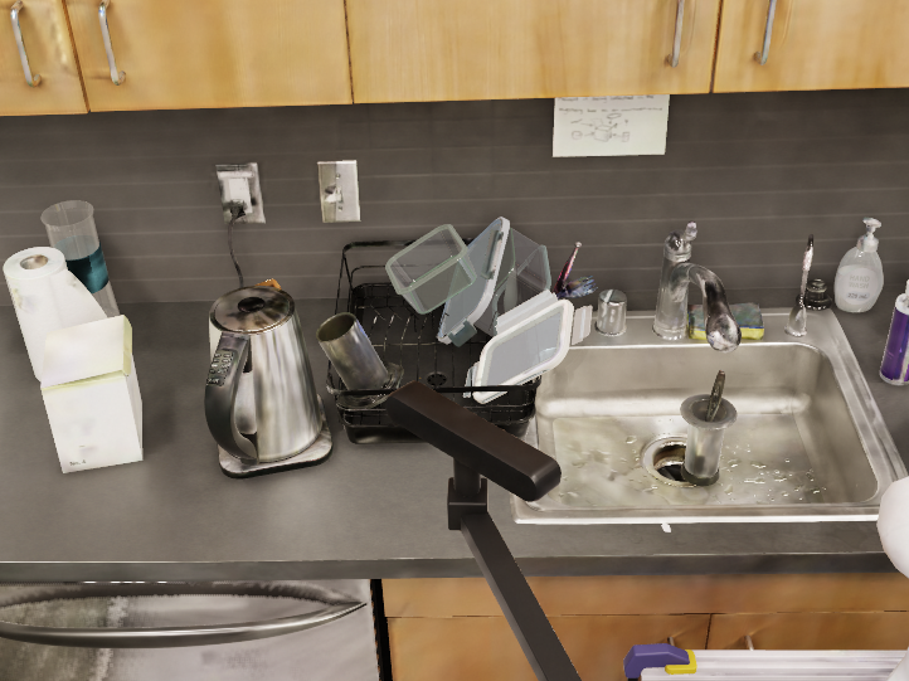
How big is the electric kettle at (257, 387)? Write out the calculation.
Actual size ≈ 25.3 cm
Edges: (236, 289), (273, 461)
Apparent size = √((273 - 236)² + (461 - 289)²) = 176 px
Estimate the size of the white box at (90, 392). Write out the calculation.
Actual size ≈ 21.0 cm
Edges: (80, 325), (103, 466)
Apparent size = √((103 - 80)² + (466 - 325)²) = 143 px
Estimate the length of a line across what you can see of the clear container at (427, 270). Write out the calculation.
Actual size ≈ 12.9 cm
Edges: (396, 293), (467, 248)
Apparent size = √((467 - 396)² + (293 - 248)²) = 84 px
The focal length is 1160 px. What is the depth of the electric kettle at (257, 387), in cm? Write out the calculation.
Distance = focal length · actual size / apparent size = 1160 · 25.3 / 176 = 166.8 cm
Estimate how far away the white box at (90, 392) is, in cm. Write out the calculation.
Distance = focal length · actual size / apparent size = 1160 · 21.0 / 143 = 170.3 cm
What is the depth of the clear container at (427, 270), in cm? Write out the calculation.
Distance = focal length · actual size / apparent size = 1160 · 12.9 / 84 = 178.1 cm
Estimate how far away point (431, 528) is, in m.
1.580
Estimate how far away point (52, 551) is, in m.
1.573
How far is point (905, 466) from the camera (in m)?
1.640
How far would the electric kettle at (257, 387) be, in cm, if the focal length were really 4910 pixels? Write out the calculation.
Distance = focal length · actual size / apparent size = 4910 · 25.3 / 176 = 705.8 cm
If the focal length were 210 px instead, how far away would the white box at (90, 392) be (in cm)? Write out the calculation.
Distance = focal length · actual size / apparent size = 210 · 21.0 / 143 = 30.8 cm
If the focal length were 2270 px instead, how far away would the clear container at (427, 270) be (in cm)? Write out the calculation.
Distance = focal length · actual size / apparent size = 2270 · 12.9 / 84 = 348.6 cm
